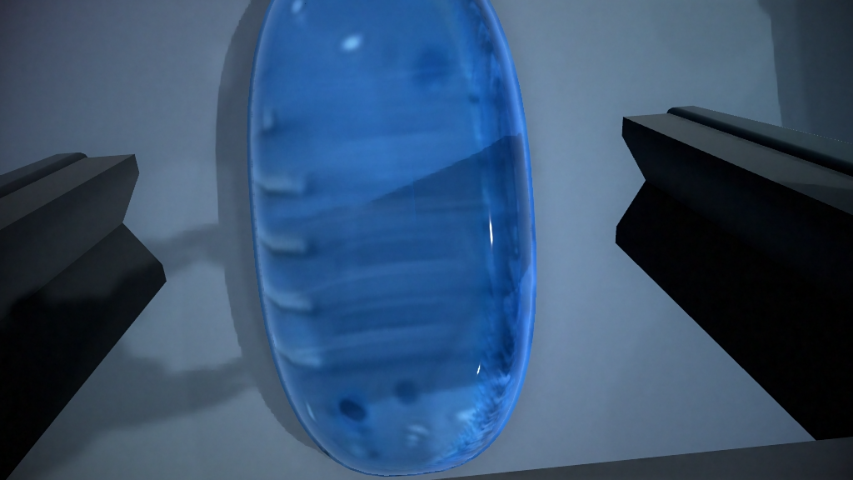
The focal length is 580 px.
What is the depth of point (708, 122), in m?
0.081
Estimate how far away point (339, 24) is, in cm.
10.5
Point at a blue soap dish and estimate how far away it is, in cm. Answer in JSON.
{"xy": [377, 206], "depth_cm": 10.6}
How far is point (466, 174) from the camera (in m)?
0.107
